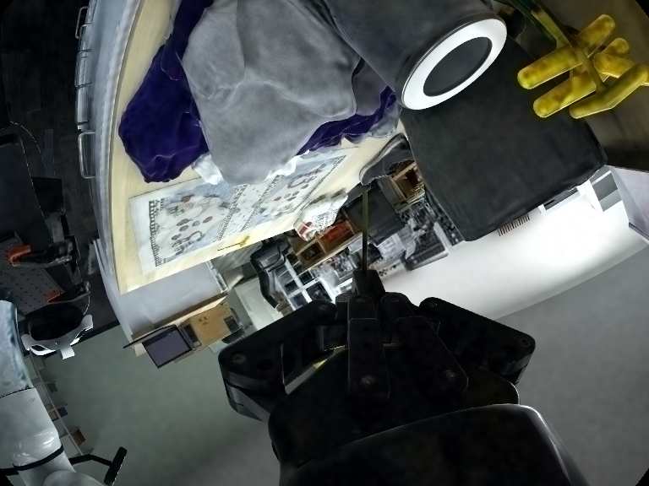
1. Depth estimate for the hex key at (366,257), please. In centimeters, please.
I'd estimate 16.4 cm.
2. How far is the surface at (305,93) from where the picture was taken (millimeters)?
It's roughly 173 mm from the lens.
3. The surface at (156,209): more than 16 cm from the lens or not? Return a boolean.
True
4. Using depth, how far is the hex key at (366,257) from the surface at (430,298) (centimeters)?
approx 5.0 cm
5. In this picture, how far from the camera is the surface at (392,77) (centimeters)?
Around 13.7 cm.
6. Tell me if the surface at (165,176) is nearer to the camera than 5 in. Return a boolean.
False
